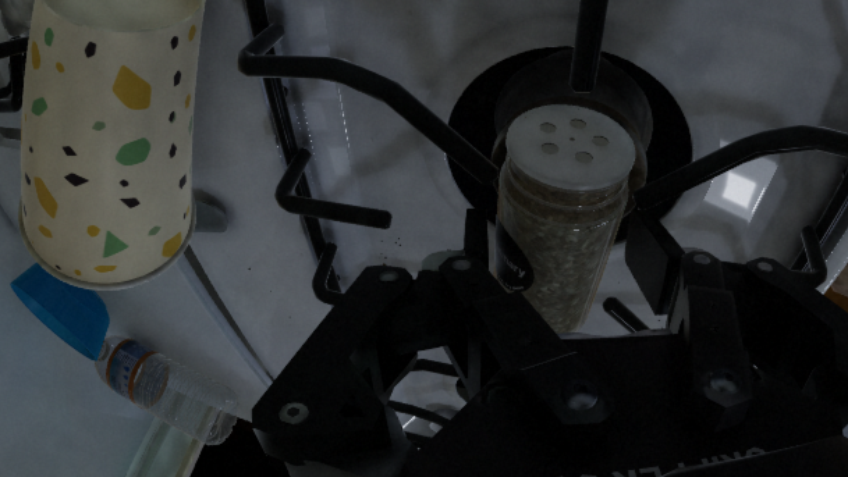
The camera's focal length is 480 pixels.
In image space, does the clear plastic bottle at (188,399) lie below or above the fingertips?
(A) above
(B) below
(B) below

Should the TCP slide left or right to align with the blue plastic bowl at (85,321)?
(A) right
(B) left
(B) left

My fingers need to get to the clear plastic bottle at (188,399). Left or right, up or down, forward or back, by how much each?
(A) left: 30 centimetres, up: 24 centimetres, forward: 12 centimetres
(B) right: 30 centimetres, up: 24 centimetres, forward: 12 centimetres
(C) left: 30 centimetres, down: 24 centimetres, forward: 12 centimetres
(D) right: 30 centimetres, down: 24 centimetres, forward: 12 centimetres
(C) left: 30 centimetres, down: 24 centimetres, forward: 12 centimetres

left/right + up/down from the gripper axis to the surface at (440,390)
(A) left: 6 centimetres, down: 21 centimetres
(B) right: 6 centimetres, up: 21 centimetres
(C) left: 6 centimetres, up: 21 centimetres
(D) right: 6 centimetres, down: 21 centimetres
(A) left: 6 centimetres, down: 21 centimetres

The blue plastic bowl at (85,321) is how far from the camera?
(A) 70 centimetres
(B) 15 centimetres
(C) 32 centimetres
(C) 32 centimetres

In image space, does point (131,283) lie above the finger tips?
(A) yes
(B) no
(B) no

